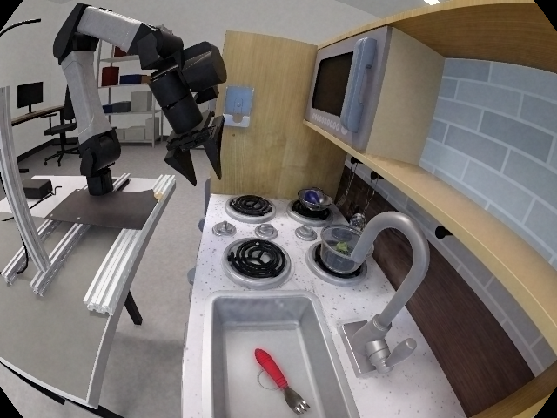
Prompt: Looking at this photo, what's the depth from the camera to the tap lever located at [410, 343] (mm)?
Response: The distance from the camera to the tap lever located at [410, 343] is 191 millimetres.

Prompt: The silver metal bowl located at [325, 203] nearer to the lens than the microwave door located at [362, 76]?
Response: no

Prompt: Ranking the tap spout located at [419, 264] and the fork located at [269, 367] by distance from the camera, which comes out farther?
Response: Of the pair the tap spout located at [419, 264] and the fork located at [269, 367], the one farther out is the fork.

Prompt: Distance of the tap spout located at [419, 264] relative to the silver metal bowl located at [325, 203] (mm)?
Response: The vector from the silver metal bowl located at [325, 203] to the tap spout located at [419, 264] has a length of 436 millimetres.

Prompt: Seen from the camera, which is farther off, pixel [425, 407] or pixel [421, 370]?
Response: Measured from the camera, the farther of pixel [425, 407] and pixel [421, 370] is pixel [421, 370].

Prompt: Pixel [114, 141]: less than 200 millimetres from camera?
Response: no

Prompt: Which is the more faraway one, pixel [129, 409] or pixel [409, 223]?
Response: Between pixel [129, 409] and pixel [409, 223], the object deeper in the scene is pixel [129, 409].

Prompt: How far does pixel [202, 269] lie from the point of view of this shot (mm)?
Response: Seen from the camera, pixel [202, 269] lies at a depth of 381 millimetres.

